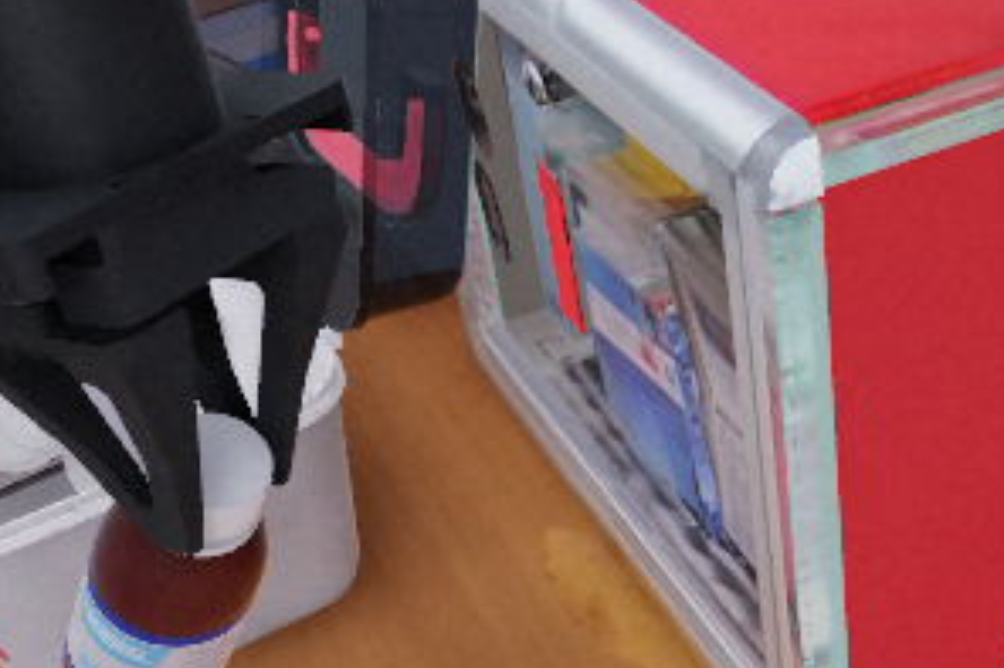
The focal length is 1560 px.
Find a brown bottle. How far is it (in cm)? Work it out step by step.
Pixel: (157, 629)
Opposite edges: (91, 539), (250, 603)
Size in pixels = √((250 − 91)² + (603 − 539)²) = 171 px
True size ≈ 4.4 cm
Distance = focal length × true size / size in pixels = 1560 × 4.4 / 171 = 40.1 cm
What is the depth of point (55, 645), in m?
0.558
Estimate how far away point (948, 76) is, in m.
0.420
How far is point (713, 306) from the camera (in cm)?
53.2
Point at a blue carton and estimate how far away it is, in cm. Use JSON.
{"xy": [676, 452], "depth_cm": 60.6}
